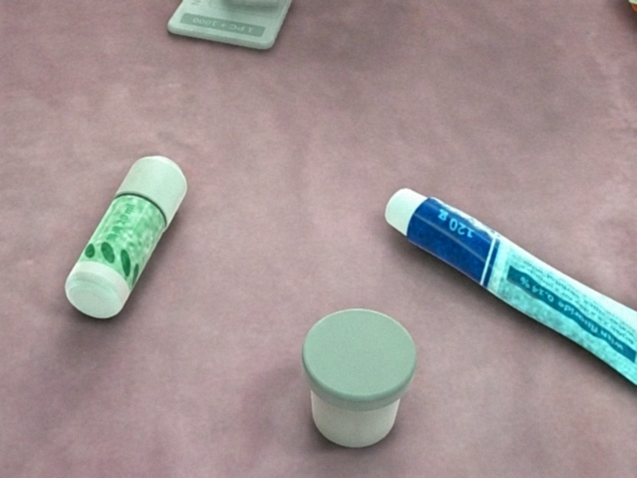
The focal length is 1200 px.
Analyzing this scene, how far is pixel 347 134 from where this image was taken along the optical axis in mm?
787

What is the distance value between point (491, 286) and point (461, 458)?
11.0 centimetres

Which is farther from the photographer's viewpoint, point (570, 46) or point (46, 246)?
point (570, 46)

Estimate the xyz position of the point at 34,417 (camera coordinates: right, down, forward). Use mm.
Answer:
(-148, 93, 629)

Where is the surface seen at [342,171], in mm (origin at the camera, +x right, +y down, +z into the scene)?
(15, -43, 763)

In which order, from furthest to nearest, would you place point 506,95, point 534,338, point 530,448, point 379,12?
point 379,12
point 506,95
point 534,338
point 530,448

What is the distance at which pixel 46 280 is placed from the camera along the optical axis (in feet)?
2.276

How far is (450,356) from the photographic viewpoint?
2.178 feet

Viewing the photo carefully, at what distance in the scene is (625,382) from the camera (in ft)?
2.148

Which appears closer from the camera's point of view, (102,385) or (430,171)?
(102,385)

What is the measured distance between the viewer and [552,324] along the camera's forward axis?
666 millimetres

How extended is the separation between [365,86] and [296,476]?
0.312m

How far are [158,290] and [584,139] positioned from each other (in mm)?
300

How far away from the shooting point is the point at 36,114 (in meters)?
0.792

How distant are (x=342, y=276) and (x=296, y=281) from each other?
0.090 feet

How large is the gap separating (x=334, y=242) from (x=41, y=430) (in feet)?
0.675

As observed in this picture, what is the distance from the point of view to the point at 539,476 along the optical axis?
2.009 ft

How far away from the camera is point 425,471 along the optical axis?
0.613 metres

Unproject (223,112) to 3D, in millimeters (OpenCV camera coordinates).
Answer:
(-63, -84, 799)

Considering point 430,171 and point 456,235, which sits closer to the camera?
point 456,235

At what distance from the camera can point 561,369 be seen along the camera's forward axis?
2.164ft

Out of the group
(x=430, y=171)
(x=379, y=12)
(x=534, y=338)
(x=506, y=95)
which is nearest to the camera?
(x=534, y=338)

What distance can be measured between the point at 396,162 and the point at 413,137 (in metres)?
0.027
